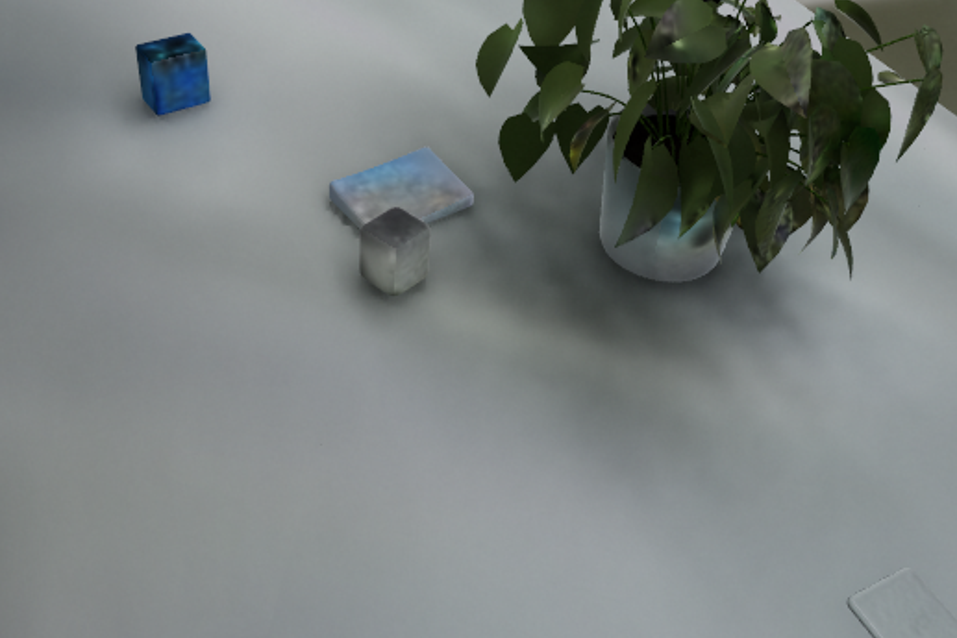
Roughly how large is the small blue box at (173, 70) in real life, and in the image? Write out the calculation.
Actual span: about 7.4 cm
Endpoints: (166, 38), (182, 108)
Span in the image = sqrt((182 - 166)^2 + (108 - 38)^2) = 72 px
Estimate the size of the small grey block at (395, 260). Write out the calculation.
Actual span: about 7.9 cm
Endpoints: (395, 207), (395, 295)
Span in the image = 295 - 207 = 88 px
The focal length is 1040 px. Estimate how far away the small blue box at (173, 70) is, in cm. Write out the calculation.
Distance from the camera = focal length * actual span / span in the image = 1040 * 7.4 / 72 = 106.9 cm
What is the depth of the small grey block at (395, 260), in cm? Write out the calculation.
Distance from the camera = focal length * actual span / span in the image = 1040 * 7.9 / 88 = 93.4 cm
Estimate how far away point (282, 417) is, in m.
0.824
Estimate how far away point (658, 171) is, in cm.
85.7
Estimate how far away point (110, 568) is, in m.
0.706
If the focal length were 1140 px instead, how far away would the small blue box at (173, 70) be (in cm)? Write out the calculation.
Distance from the camera = focal length * actual span / span in the image = 1140 * 7.4 / 72 = 117.2 cm
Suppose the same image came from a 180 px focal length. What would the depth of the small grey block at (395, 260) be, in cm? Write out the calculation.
Distance from the camera = focal length * actual span / span in the image = 180 * 7.9 / 88 = 16.2 cm
